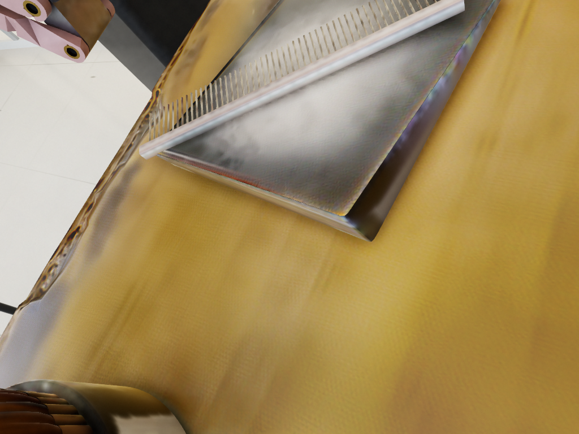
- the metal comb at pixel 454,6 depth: 13.1 centimetres.
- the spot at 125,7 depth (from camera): 45.4 centimetres.
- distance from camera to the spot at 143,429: 10.8 centimetres.
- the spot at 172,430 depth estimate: 11.6 centimetres.
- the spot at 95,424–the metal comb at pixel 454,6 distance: 15.8 centimetres.
